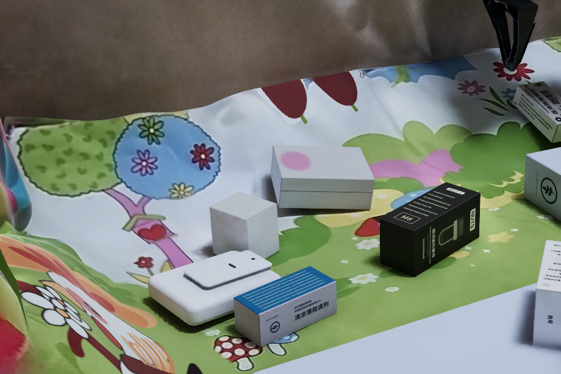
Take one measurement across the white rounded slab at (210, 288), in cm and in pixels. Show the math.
True size: about 8.4 cm
Opposite edges: (161, 304), (270, 270)
Size in pixels = sqrt((270 - 161)^2 + (304 - 270)^2) = 114 px
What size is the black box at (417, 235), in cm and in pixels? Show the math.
True size: about 9.3 cm
Opposite edges: (379, 256), (480, 202)
Size in pixels = sqrt((480 - 379)^2 + (256 - 202)^2) = 115 px
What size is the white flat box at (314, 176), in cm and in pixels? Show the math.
True size: about 9.4 cm
Opposite edges: (270, 176), (374, 178)
Size in pixels = sqrt((374 - 270)^2 + (178 - 176)^2) = 104 px
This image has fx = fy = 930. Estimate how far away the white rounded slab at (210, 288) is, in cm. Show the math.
Distance from the camera = focal length * true size / size in pixels = 930 * 8.4 / 114 = 68.5 cm
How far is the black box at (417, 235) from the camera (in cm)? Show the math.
Distance from the camera = focal length * true size / size in pixels = 930 * 9.3 / 115 = 75.2 cm
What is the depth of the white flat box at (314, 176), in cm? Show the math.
Distance from the camera = focal length * true size / size in pixels = 930 * 9.4 / 104 = 84.1 cm
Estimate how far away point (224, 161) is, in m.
0.869
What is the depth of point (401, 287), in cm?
67.8
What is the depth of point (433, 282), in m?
0.682
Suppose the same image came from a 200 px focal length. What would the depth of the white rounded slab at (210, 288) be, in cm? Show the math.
Distance from the camera = focal length * true size / size in pixels = 200 * 8.4 / 114 = 14.7 cm
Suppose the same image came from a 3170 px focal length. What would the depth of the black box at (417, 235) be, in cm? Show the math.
Distance from the camera = focal length * true size / size in pixels = 3170 * 9.3 / 115 = 256.4 cm
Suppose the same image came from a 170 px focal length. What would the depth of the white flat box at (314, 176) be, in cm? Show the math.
Distance from the camera = focal length * true size / size in pixels = 170 * 9.4 / 104 = 15.4 cm
